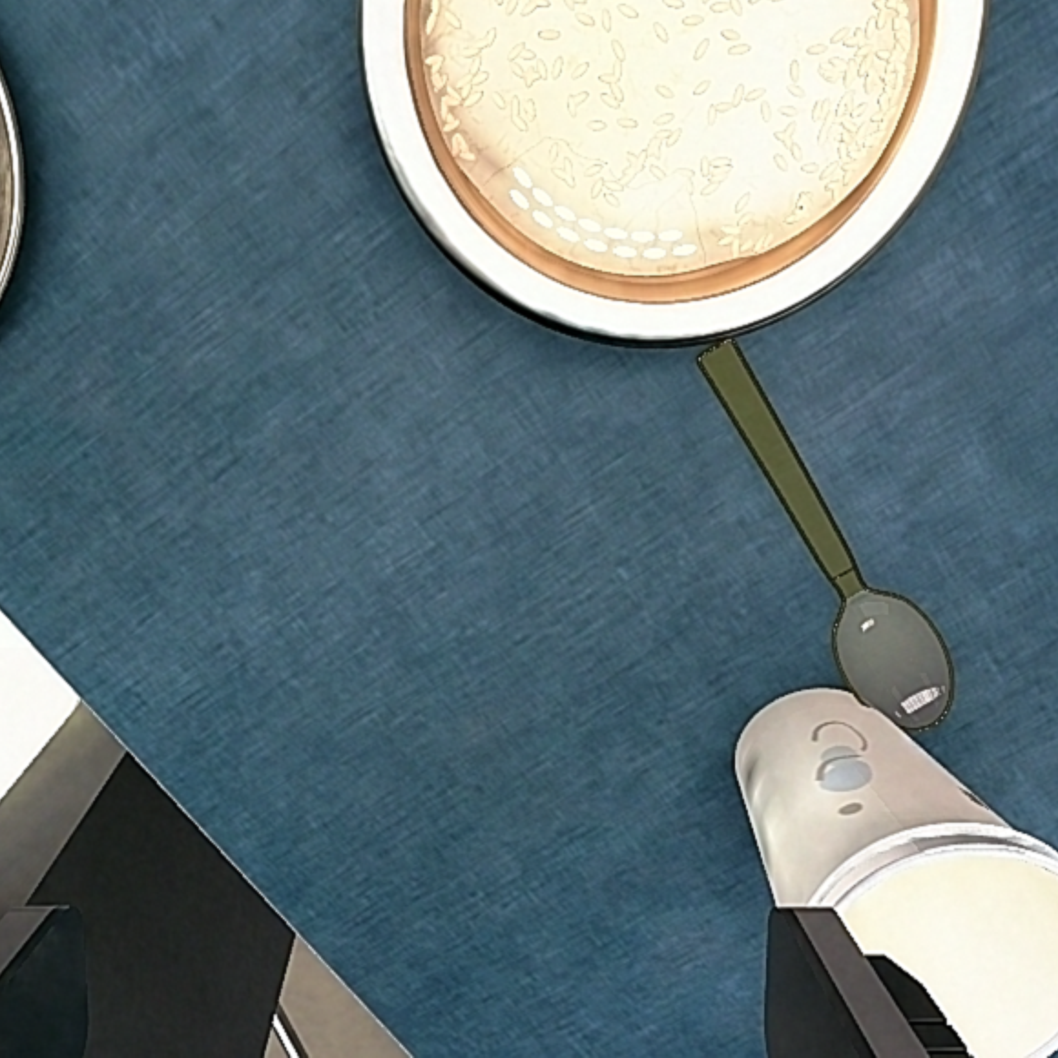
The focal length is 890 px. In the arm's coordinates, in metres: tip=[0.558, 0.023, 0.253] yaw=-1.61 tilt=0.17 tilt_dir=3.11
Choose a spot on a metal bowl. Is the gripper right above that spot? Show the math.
Metal bowl: at (462, 217)
Where the gripper would land: (460, 530)
Offset right in the picture ≈ 0.002 m
Offset up in the picture ≈ 0.090 m
Picture right, in the arm's axes = (cos(yaw), sin(yaw)) = (cos(-1.61), sin(-1.61)) = (-0.039, -0.999)
Picture up, in the arm's axes = (-sin(yaw), cos(yaw)) = (0.999, -0.039)
Move = offset right · picture right + offset up · picture up = 0.002 · (-0.039, -0.999) + 0.090 · (0.999, -0.039) = (0.090, -0.006) m
Goal = tip + move = (0.558, 0.023) + (0.090, -0.006) = (0.648, 0.017) m
Length of the move = √(0.090² + (-0.006)²) = 0.090 m
Lined up (within 0.02 m)? 0.090 ≥ 0.02, so no
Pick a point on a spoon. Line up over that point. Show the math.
Spoon: at (880, 635)
Where the gripper would land: (460, 530)
Offset right in the picture ≈ 0.130 m
Offset up in the picture ≈ -0.035 m
Picture right, in the arm's axes = (cos(yaw), sin(yaw)) = (cos(-1.61), sin(-1.61)) = (-0.039, -0.999)
Picture up, in the arm's axes = (-sin(yaw), cos(yaw)) = (0.999, -0.039)
Move = offset right · picture right + offset up · picture up = 0.130 · (-0.039, -0.999) + (-0.035) · (0.999, -0.039) = (-0.040, -0.129) m
Goal = tip + move = (0.558, 0.023) + (-0.040, -0.129) = (0.518, -0.106) m
Length of the move = √((-0.040)² + (-0.129)²) = 0.135 m
Lined up to begin with (within 0.02 m)? 0.135 ≥ 0.02, so no
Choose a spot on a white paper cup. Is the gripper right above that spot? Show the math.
White paper cup: at (869, 798)
Where the gripper would land: (460, 530)
Offset right in the picture ≈ 0.103 m
Offset up in the picture ≈ -0.048 m
Picture right, in the arm's axes = (cos(yaw), sin(yaw)) = (cos(-1.61), sin(-1.61)) = (-0.039, -0.999)
Picture up, in the arm's axes = (-sin(yaw), cos(yaw)) = (0.999, -0.039)
Move = offset right · picture right + offset up · picture up = 0.103 · (-0.039, -0.999) + (-0.048) · (0.999, -0.039) = (-0.052, -0.101) m
Goal = tip + move = (0.558, 0.023) + (-0.052, -0.101) = (0.506, -0.078) m
Length of the move = √((-0.052)² + (-0.101)²) = 0.114 m
Lined up (within 0.02 m)? 0.114 ≥ 0.02, so no
